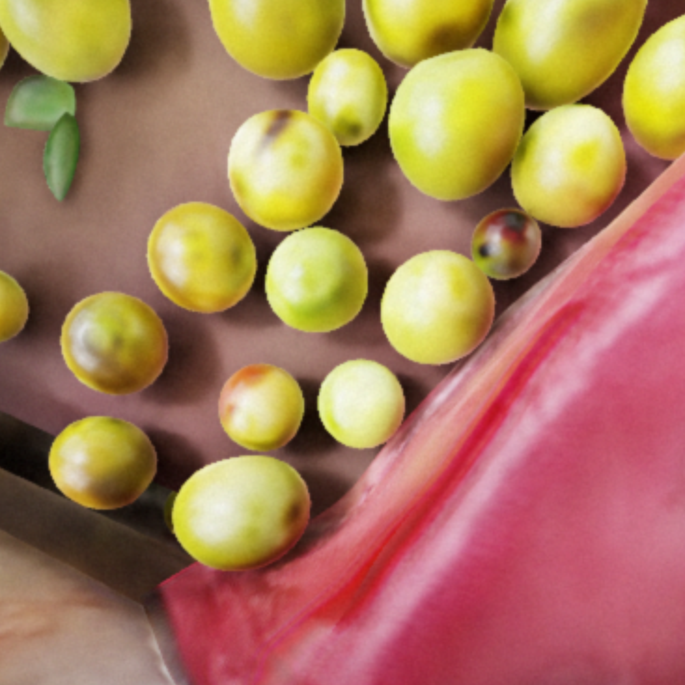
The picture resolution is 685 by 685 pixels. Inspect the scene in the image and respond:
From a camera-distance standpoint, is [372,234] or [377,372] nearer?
[377,372]

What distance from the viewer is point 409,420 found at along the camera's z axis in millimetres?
206

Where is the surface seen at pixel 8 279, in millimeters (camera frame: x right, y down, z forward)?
(-117, -19, 210)

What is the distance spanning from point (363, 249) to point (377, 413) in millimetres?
65

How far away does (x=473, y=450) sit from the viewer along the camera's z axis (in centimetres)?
12.6

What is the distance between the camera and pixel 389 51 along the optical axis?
0.21m

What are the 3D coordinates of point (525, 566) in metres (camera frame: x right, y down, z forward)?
(0.045, 0.056, 0.135)

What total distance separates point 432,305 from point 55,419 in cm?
14.8

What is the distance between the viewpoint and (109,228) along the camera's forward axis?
0.23 metres

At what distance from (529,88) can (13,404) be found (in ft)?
0.69

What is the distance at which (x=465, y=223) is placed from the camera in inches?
8.60

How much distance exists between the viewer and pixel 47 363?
0.22 meters

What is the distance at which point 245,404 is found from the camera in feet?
0.61

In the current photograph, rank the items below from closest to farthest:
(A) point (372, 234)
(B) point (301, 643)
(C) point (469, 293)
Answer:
(B) point (301, 643), (C) point (469, 293), (A) point (372, 234)

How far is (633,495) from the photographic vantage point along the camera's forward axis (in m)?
0.14

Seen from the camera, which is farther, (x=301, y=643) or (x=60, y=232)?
(x=60, y=232)

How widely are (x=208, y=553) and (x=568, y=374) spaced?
0.12m

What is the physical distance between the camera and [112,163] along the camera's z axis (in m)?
0.23

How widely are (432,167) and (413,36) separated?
0.04 meters

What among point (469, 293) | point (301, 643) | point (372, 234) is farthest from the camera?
point (372, 234)

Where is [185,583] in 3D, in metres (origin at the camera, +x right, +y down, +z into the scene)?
(-0.060, 0.092, 0.207)

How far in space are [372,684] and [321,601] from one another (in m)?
0.02
